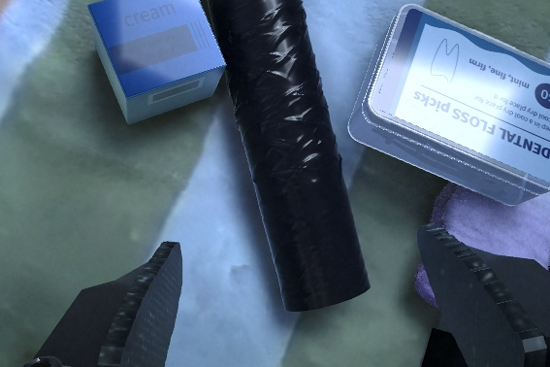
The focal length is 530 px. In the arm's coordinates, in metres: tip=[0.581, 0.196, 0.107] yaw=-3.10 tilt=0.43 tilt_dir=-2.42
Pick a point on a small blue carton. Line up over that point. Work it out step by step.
Small blue carton: at (128, 35)
Spot straight below the gripper: (214, 228)
Offset right in the picture ~ -0.033 m
Offset up in the picture ~ 0.072 m
Picture right, in the arm's axes = (cos(yaw), sin(yaw)) = (cos(-3.10), sin(-3.10)) = (-0.999, -0.042)
Picture up, in the arm's axes = (-sin(yaw), cos(yaw)) = (0.042, -0.999)
Move = offset right * picture right + offset up * picture up = -0.033 * (-0.999, -0.042) + 0.072 * (0.042, -0.999) = (0.036, -0.071) m
Goal = tip + move = (0.581, 0.196) + (0.036, -0.071) = (0.617, 0.125) m
Length of the move = sqrt(0.036**2 + (-0.071)**2) = 0.080 m
Lined up to begin with (within 0.02 m)? 0.080 >= 0.02, so no
